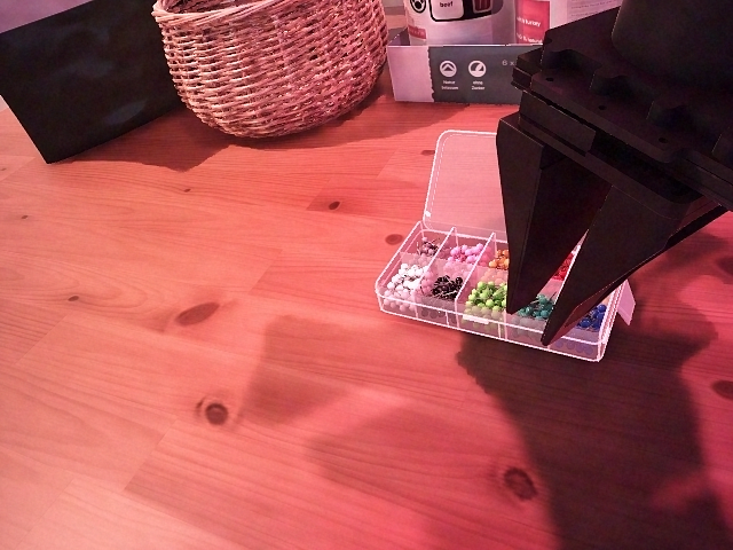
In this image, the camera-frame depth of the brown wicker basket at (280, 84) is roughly 492 mm.
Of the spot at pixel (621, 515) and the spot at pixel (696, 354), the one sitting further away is the spot at pixel (696, 354).
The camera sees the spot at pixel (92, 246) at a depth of 464 mm.
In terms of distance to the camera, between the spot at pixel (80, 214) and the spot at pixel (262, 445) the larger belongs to the spot at pixel (80, 214).
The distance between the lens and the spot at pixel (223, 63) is 485 mm.
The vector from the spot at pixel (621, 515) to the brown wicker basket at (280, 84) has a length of 406 mm.
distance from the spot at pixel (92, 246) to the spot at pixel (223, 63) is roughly 184 mm
